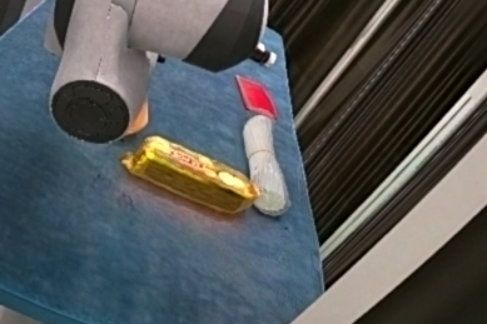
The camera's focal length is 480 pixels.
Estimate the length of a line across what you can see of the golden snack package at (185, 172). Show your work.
Physical span: about 17.9 cm
Opposite edges: (136, 152), (254, 201)
Span in the image = sqrt((254 - 136)^2 + (201 - 152)^2) = 128 px
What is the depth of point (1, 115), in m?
0.529
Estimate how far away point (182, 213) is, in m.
0.612
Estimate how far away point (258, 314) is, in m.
0.559
